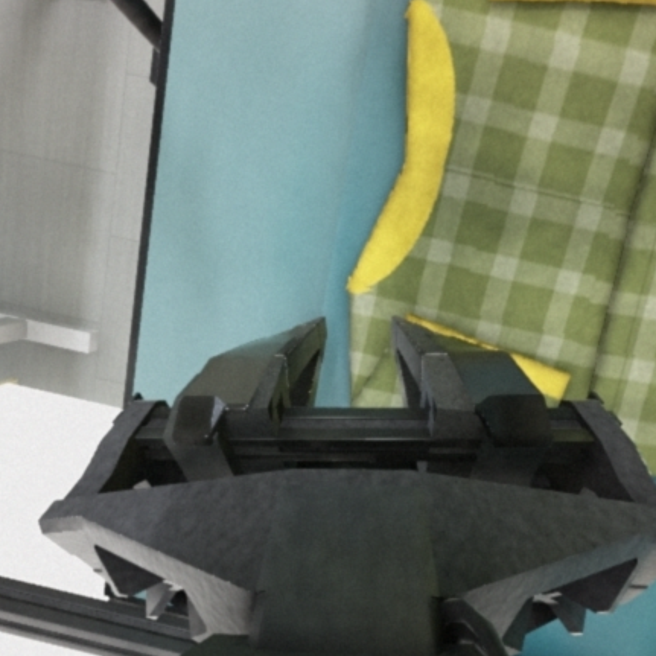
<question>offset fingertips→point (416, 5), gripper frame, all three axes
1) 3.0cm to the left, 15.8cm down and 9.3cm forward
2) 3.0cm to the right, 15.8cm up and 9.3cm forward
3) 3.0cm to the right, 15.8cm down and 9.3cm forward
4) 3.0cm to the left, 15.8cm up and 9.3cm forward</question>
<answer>2)</answer>
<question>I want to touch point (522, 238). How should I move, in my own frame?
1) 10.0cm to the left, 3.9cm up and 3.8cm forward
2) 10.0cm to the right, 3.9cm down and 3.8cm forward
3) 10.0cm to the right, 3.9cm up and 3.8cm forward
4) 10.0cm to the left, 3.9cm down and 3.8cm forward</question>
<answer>3)</answer>
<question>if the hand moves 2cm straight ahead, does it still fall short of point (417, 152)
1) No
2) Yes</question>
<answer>2)</answer>
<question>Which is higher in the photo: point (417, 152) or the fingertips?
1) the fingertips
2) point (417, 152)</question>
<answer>2)</answer>
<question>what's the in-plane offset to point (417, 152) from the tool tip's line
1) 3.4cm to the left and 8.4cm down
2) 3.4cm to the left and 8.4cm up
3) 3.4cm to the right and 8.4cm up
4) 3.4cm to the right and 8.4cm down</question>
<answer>3)</answer>
